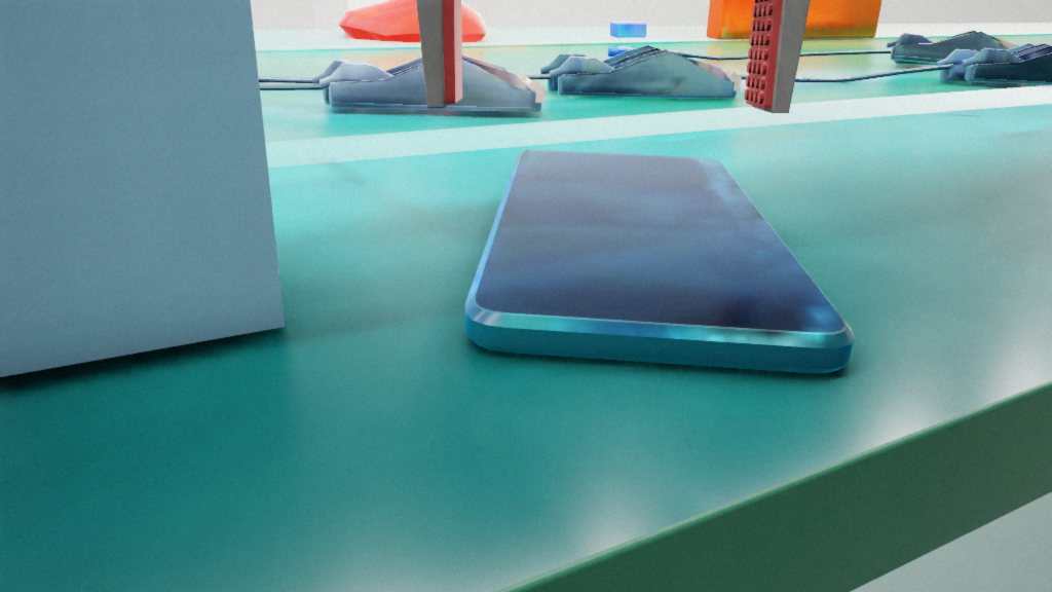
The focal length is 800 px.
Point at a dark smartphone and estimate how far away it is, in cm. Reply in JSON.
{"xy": [656, 261], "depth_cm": 19.7}
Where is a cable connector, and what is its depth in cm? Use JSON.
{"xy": [569, 78], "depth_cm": 55.3}
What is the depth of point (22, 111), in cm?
14.0
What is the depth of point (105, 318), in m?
0.16
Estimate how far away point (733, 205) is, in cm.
24.9
